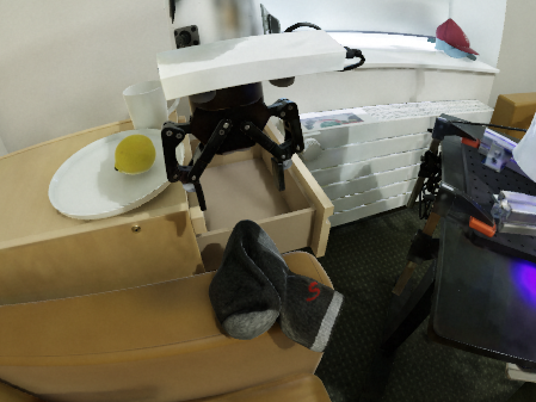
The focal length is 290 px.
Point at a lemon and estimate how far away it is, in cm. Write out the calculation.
Position in the image: (128, 158)
Edge pixels: (135, 133), (135, 174)
Size in the image = 174 - 133 = 41 px
Actual size ≈ 6.7 cm
Depth = focal length * actual size / size in the image = 290 * 6.7 / 41 = 47.4 cm
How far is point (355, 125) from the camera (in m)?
0.837
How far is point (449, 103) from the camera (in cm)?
99.7
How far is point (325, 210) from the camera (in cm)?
48.6
